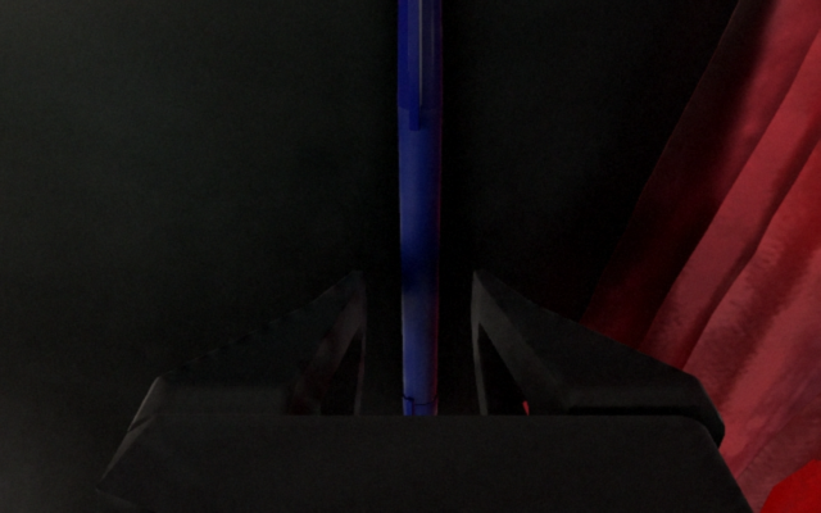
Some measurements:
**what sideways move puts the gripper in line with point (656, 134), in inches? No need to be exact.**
right by 2 inches

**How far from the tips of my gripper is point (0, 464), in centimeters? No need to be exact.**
approx. 16 centimeters

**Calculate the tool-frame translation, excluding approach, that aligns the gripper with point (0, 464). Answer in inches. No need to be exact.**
left by 6 inches, down by 3 inches

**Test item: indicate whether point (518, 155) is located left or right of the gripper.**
right

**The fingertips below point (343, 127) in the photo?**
yes

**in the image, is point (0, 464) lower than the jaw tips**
yes

